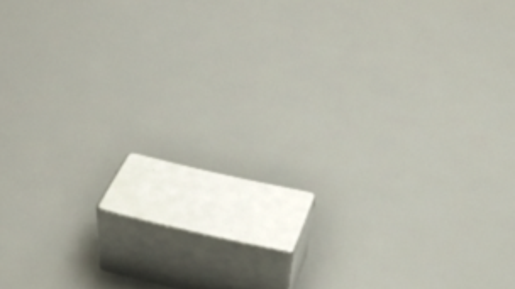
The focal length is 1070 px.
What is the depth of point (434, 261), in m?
0.256
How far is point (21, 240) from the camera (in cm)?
25.0
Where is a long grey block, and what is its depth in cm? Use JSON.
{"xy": [226, 259], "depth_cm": 23.2}
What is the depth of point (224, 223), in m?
0.231
